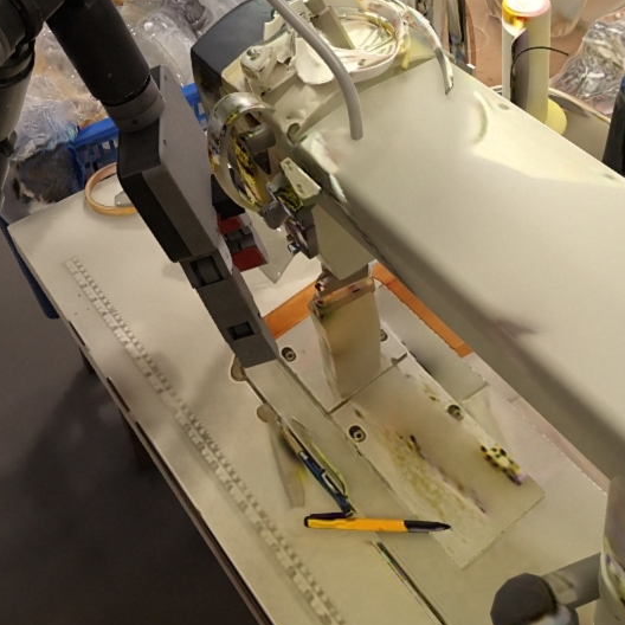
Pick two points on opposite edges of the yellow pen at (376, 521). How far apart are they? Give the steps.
Real span ≈ 12.7 cm
Endpoints: (304, 518), (450, 526)
Span in the image = √((450 − 304)² + (526 − 518)²) = 146 px
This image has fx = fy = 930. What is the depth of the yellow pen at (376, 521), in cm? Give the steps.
Distance = focal length × real span ÷ span in the image = 930 × 12.7 ÷ 146 = 80.9 cm
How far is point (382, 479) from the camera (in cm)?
84.6
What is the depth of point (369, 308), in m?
0.823
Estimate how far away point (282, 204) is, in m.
0.571
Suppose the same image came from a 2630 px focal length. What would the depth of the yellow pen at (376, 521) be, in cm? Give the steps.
Distance = focal length × real span ÷ span in the image = 2630 × 12.7 ÷ 146 = 228.8 cm
